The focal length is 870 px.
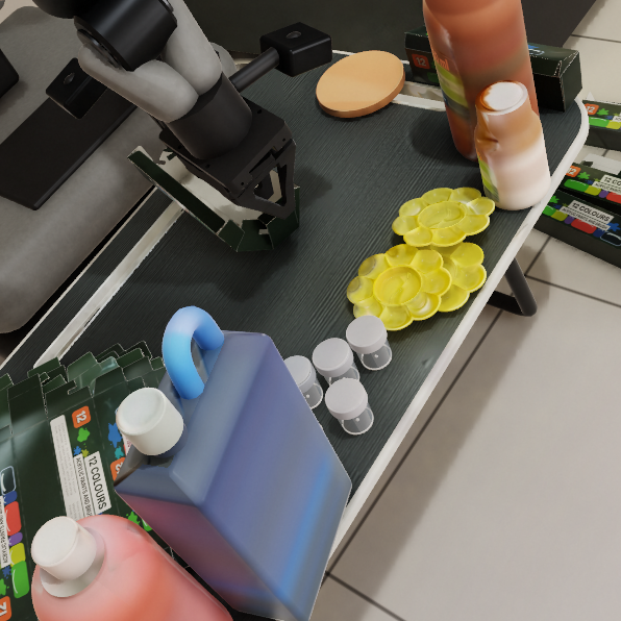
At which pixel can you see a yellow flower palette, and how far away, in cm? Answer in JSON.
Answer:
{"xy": [382, 292], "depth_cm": 69.5}

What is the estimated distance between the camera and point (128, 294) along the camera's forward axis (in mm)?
802

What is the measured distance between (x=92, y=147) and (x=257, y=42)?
40.1cm

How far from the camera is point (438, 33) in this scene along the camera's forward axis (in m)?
0.664

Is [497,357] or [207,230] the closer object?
[207,230]

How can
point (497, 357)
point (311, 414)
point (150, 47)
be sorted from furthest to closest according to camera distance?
1. point (497, 357)
2. point (150, 47)
3. point (311, 414)

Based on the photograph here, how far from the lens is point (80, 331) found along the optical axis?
2.649 feet

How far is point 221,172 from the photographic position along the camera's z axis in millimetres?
638

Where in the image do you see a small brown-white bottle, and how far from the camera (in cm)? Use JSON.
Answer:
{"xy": [507, 178], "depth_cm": 68.7}

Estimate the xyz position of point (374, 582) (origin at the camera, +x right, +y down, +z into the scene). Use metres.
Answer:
(0.061, 0.259, 0.829)

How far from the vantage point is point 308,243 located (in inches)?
30.26

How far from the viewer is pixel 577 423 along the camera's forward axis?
2.827 feet

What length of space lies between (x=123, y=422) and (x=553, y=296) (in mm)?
654

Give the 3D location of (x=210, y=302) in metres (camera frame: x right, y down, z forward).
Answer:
(-0.087, -0.007, 0.762)

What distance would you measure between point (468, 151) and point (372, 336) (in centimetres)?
21.3

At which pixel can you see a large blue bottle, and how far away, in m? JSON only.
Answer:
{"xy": [252, 531], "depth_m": 0.475}

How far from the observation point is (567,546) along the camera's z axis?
79.3 centimetres

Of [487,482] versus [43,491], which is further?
[487,482]

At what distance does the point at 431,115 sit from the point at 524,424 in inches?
12.64

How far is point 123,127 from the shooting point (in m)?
1.060
